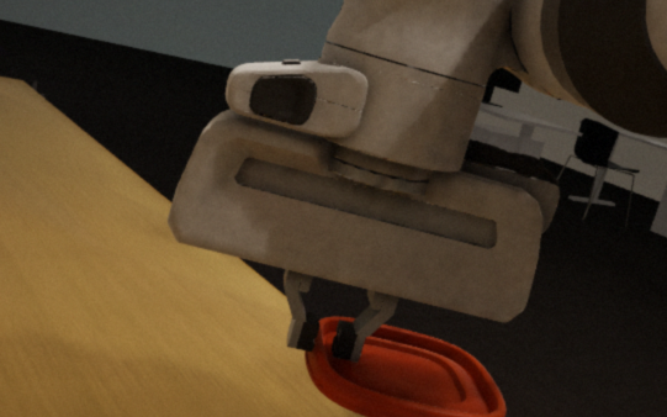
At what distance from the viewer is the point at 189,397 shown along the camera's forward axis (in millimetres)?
626

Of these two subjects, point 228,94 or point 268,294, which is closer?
point 228,94

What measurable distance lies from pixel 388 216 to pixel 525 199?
2.89 inches

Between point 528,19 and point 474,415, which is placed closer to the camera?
point 528,19

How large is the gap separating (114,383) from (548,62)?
0.408 m

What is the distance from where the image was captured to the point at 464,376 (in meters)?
0.490

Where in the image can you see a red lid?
(384, 370)

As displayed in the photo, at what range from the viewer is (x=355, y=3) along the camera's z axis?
40.6 centimetres

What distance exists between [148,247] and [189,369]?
29.7cm

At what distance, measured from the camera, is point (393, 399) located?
0.420 metres

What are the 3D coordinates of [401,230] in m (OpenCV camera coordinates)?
(0.036, 0.011, 0.436)

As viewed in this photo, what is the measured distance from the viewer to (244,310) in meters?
0.833

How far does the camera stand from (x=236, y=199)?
1.398 feet

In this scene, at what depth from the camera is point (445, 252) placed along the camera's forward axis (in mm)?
440

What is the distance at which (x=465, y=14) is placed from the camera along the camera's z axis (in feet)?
1.287

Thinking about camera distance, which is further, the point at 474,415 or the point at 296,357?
the point at 296,357

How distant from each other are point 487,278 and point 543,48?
0.134 metres

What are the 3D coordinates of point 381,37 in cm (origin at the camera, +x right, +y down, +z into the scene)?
(2.3, -8.2, 39.3)
